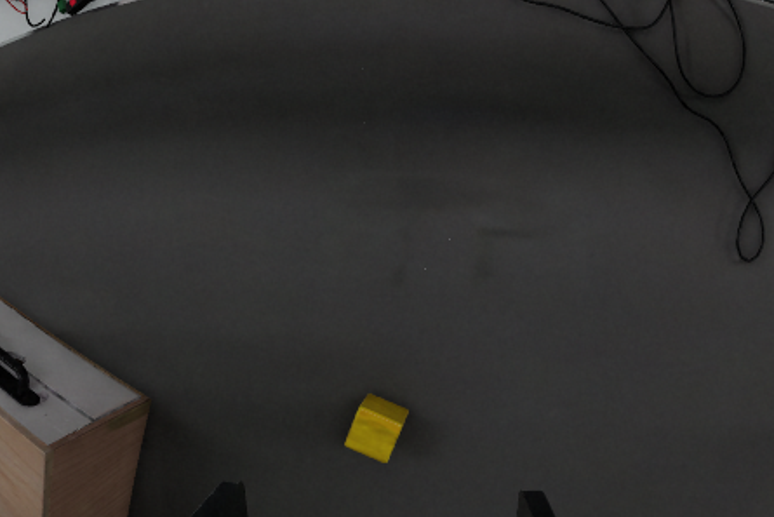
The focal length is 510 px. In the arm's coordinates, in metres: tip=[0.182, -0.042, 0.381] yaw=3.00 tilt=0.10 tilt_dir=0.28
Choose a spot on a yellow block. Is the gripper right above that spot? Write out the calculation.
Yellow block: pixel (373, 441)
Going straight down, the gripper lands at: (451, 317)
Error right in the image ≈ -0.080 m
Error up in the image ≈ -0.124 m
Image right, in the arm's axes = (cos(yaw), sin(yaw)) = (cos(3.00), sin(3.00)) = (-0.990, 0.141)
Image up, in the arm's axes = (-sin(yaw), cos(yaw)) = (-0.141, -0.990)
Move = error right × image right + error up × image up = -0.080 × (-0.990, 0.141) + (-0.124) × (-0.141, -0.990) = (0.097, 0.111) m
New position = tip + move = (0.182, -0.042) + (0.097, 0.111) = (0.279, 0.069) m
Distance to move = √(0.097² + 0.111²) = 0.147 m
Lined up (within 0.02 m)? 0.147 ≥ 0.02, so no
